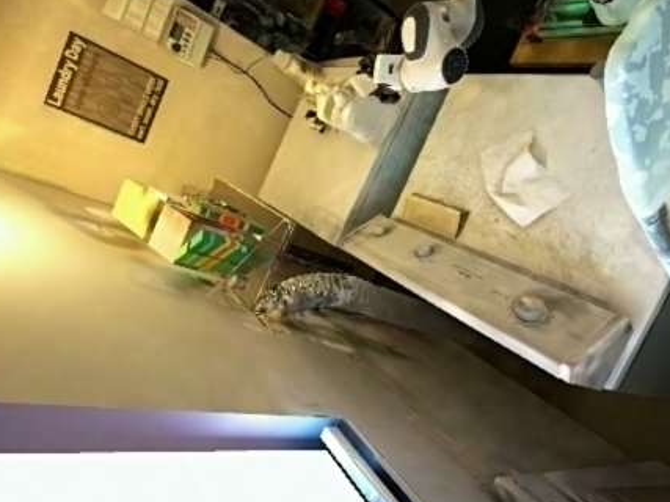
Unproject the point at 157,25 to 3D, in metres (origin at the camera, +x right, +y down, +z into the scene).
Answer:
(-0.711, -0.898, 1.615)

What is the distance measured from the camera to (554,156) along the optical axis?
1.073m

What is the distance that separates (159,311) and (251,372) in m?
0.269

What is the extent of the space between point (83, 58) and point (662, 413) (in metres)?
2.428

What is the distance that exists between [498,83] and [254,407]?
1.084 metres

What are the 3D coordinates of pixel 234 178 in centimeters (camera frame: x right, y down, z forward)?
(-48.7, -35.0, 200.0)

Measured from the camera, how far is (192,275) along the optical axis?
4.360 ft

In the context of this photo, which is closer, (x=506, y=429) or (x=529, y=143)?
(x=529, y=143)

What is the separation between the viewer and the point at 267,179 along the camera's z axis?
195.8 cm

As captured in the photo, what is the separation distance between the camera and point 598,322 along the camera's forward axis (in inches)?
33.29

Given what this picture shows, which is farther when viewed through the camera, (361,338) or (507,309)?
(361,338)

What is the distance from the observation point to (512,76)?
1.215 metres

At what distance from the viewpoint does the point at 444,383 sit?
1450 millimetres

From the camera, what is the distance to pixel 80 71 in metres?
1.521

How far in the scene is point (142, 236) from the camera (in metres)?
1.402

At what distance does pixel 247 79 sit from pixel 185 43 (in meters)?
0.307

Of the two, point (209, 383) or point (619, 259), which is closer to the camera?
point (209, 383)

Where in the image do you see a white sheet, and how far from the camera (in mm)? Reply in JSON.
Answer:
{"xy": [521, 178], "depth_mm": 1112}
